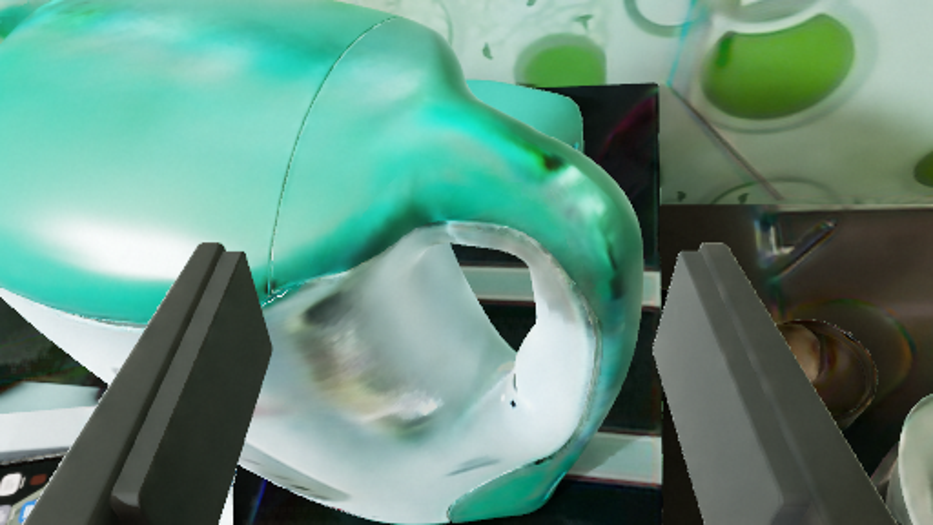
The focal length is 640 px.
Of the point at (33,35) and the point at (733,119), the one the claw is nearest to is the point at (33,35).
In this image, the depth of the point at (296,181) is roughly twelve centimetres.
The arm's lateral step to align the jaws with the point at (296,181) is three centimetres to the left.
